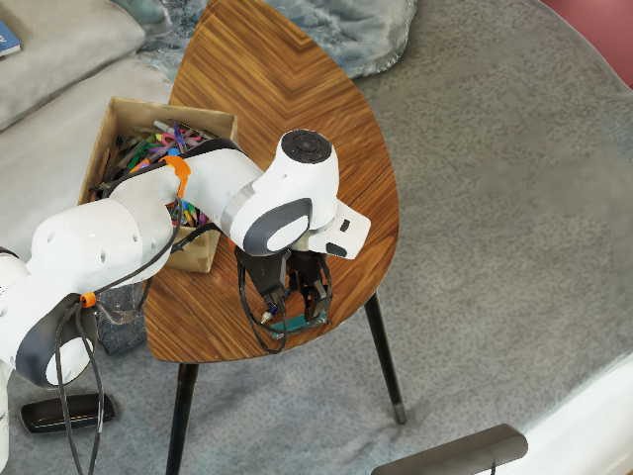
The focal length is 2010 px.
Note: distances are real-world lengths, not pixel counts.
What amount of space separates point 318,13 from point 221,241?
954mm

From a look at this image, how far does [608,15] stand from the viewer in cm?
461.6

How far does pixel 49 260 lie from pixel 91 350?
0.420ft

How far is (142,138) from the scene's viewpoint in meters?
3.179

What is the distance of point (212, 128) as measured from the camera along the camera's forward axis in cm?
312.9

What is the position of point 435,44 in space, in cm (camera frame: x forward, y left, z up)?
(396.3, -23.5, 38.1)

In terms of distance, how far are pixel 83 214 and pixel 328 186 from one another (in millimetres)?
392

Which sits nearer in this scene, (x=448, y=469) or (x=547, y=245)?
(x=448, y=469)

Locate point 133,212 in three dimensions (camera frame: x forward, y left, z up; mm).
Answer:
(2467, 225, 31)

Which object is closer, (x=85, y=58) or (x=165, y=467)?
(x=165, y=467)

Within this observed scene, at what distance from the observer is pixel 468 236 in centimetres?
368.8

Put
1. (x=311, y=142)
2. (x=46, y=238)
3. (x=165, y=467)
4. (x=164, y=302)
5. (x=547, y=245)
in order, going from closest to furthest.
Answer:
(x=46, y=238)
(x=311, y=142)
(x=164, y=302)
(x=165, y=467)
(x=547, y=245)

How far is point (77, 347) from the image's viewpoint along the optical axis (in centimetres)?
237.7

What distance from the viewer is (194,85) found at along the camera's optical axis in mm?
3273

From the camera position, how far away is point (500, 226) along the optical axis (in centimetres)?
370.5

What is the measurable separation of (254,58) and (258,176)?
67.5 cm

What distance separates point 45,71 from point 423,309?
80.9cm

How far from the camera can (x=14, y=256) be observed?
8.086ft

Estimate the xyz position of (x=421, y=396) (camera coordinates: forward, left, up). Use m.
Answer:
(3.509, -0.184, -0.277)

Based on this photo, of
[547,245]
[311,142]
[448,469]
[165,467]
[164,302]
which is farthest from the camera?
[547,245]

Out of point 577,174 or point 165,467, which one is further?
point 577,174

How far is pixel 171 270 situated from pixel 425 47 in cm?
109.3

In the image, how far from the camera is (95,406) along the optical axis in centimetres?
341.7
